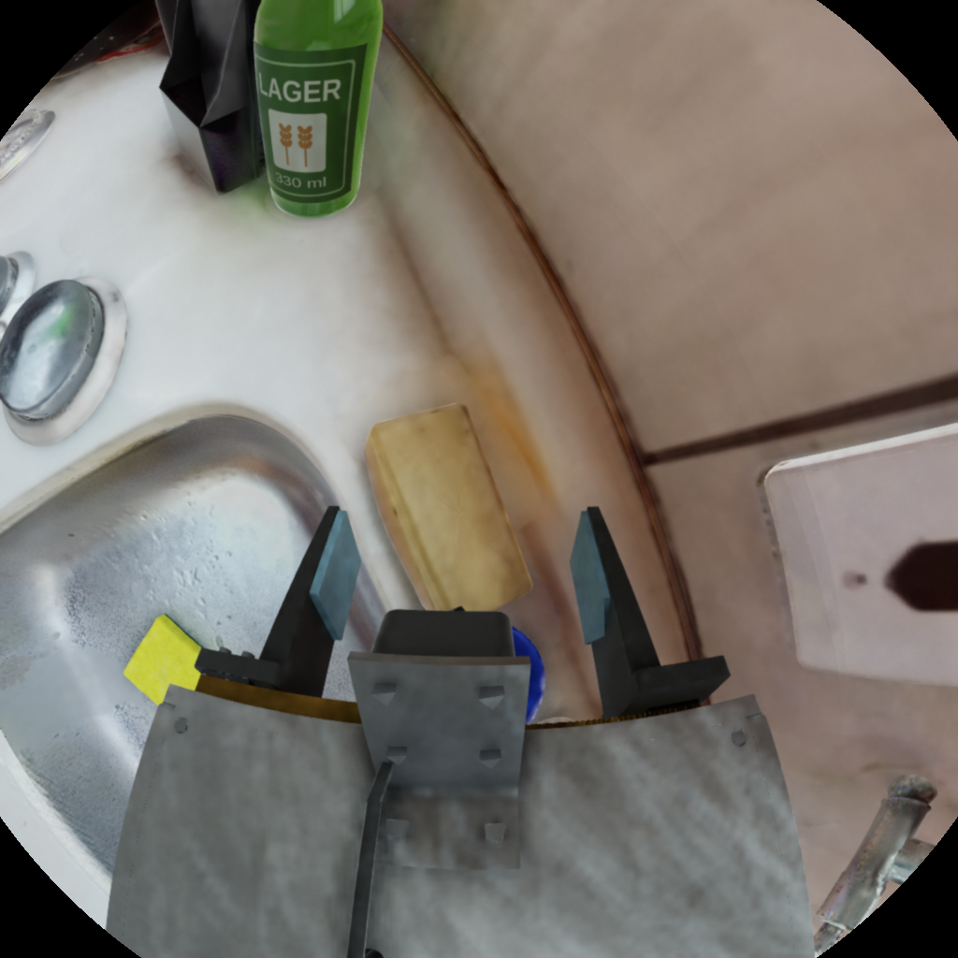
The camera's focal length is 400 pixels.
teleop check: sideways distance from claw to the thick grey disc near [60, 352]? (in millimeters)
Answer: 215 mm left
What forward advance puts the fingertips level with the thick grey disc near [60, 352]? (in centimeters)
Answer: ~3.4 cm
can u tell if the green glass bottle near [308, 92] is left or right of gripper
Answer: left
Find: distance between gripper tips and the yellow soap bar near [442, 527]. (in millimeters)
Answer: ~20 mm
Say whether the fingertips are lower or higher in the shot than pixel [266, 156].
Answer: lower
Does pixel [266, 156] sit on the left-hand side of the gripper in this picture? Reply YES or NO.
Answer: YES
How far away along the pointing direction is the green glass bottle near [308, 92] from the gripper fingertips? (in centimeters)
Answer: ~8.4 cm
